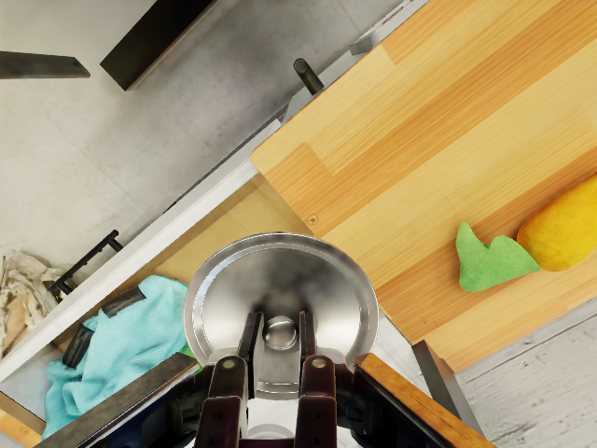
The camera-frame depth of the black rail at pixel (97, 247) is 0.719 metres.
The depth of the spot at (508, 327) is 0.293 metres.
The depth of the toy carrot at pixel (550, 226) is 0.234 metres.
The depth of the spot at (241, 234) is 0.357 metres.
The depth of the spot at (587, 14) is 0.210 metres.
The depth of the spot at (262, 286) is 0.180 metres.
